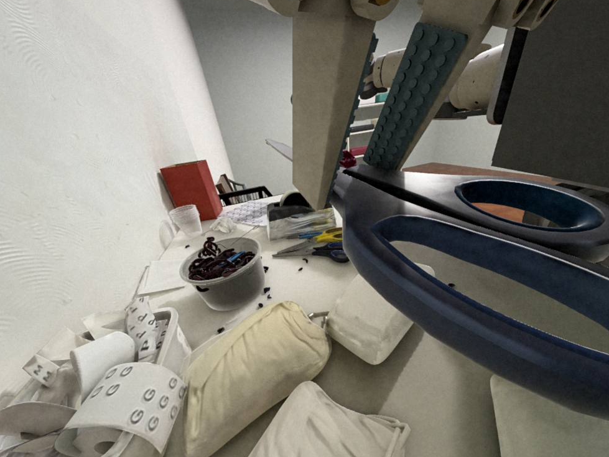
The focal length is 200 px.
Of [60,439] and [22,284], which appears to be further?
[22,284]

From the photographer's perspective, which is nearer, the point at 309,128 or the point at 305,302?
the point at 309,128

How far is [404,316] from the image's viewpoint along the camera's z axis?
0.240 meters

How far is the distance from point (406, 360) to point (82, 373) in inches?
13.77

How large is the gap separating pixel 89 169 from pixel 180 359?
416mm

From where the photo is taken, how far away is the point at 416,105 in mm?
79

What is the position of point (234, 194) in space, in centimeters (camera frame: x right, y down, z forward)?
(-47.0, -22.7, 132.0)

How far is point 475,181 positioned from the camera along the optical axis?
7.9cm

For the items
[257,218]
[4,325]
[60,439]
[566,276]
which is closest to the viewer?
[566,276]

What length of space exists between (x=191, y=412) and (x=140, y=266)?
1.382 feet

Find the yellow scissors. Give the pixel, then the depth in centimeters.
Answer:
[328, 235], 53.3 centimeters

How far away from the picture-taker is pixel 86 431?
0.164 m

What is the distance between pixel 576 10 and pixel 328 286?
51.2cm

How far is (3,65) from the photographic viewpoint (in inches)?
11.25

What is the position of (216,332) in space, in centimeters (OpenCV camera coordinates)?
(-14.1, 16.6, 31.7)

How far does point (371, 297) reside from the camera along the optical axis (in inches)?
10.19

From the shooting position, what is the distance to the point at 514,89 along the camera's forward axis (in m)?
0.347

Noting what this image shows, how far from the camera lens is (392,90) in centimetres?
8.4
